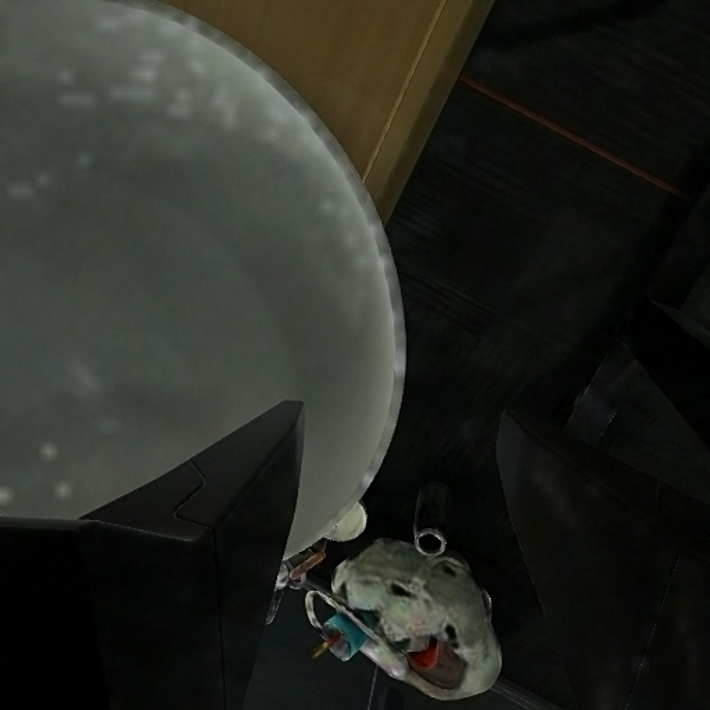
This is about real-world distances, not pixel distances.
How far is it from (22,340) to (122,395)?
0.042 metres

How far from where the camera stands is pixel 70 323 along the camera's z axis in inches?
8.46

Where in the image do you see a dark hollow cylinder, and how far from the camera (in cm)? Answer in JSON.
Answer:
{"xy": [434, 531], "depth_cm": 102.6}

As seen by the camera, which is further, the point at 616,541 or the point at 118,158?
the point at 118,158

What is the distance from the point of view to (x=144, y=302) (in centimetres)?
21.6

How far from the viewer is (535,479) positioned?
0.088m

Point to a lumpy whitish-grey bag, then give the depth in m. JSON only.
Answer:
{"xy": [452, 637], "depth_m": 1.093}

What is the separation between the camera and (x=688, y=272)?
0.865 m

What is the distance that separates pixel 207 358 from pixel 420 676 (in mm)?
1182

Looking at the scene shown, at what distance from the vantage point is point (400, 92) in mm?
173

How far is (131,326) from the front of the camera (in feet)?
0.723

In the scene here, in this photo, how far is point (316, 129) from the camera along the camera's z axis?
11.4cm

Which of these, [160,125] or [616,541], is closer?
[616,541]

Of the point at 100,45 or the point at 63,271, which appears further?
the point at 63,271

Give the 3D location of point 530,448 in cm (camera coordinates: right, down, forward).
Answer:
(3.0, 1.6, 9.0)

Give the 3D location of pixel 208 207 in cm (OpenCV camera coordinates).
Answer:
(-5.4, -5.4, 19.6)

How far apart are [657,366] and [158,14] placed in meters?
0.806

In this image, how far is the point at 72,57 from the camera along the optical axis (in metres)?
0.149

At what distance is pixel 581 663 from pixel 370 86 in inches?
6.57
